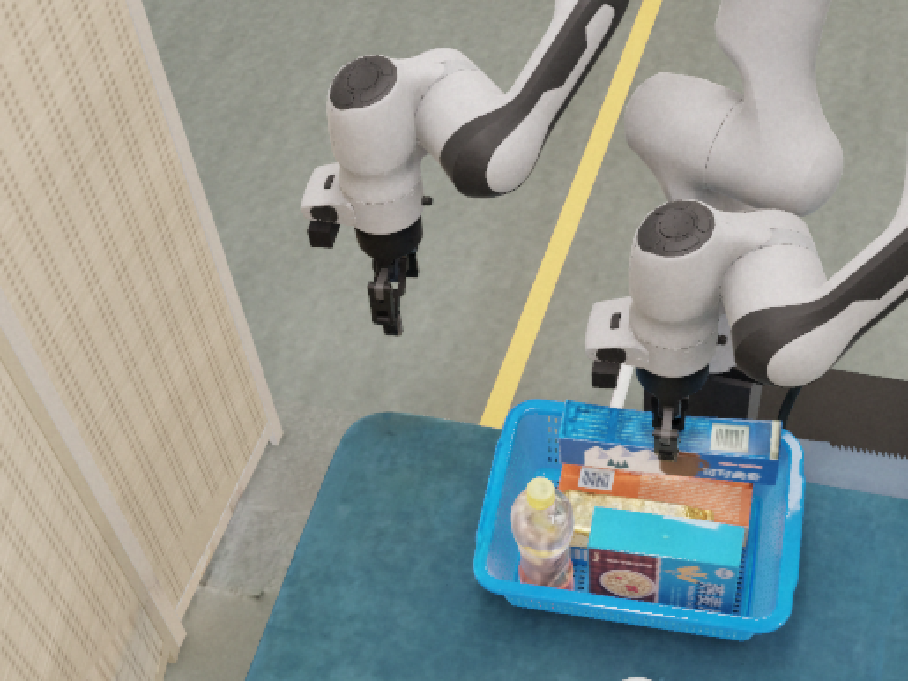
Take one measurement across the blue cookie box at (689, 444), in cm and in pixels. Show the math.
Physical size ≈ 24.0 cm
Endpoints: (559, 432), (779, 453)
Size in the image = √((779 - 559)² + (453 - 432)²) = 221 px
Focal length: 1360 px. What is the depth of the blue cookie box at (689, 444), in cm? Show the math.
Depth = focal length · physical size / size in the image = 1360 · 24.0 / 221 = 147.7 cm
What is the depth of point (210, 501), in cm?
249.2
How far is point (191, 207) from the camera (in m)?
2.18
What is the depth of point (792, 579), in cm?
147.0
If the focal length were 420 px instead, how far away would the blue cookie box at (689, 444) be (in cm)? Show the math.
Depth = focal length · physical size / size in the image = 420 · 24.0 / 221 = 45.6 cm
